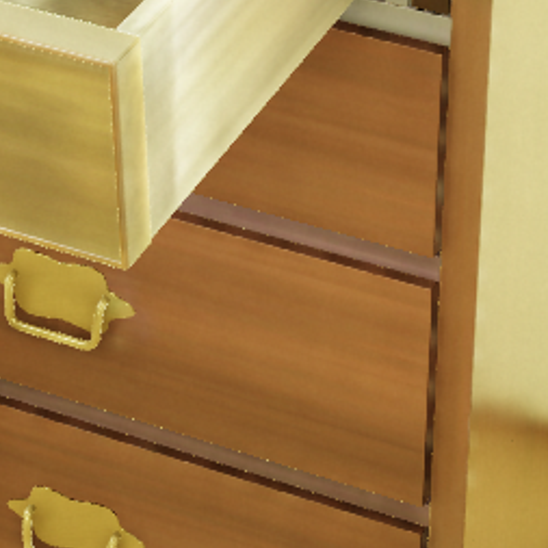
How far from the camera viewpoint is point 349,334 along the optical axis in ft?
4.52

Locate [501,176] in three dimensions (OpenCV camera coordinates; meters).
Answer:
(0.112, -0.048, 1.321)

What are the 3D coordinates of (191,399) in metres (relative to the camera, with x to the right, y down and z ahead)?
(-0.045, 0.068, 1.455)

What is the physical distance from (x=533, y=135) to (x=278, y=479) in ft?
0.82

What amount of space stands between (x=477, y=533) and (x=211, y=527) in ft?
0.50

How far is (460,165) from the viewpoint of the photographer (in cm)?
129.3

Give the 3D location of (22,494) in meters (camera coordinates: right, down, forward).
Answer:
(-0.146, 0.129, 1.560)

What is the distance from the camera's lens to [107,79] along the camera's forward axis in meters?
1.03

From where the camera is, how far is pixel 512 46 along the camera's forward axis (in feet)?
4.20

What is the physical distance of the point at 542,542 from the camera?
1.60m

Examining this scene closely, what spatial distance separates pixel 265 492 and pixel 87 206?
427 mm

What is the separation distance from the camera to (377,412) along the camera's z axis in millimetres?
1400

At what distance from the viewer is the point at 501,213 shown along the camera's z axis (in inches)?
52.65

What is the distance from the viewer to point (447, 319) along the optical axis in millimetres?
1351

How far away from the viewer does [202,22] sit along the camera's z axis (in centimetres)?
109.1
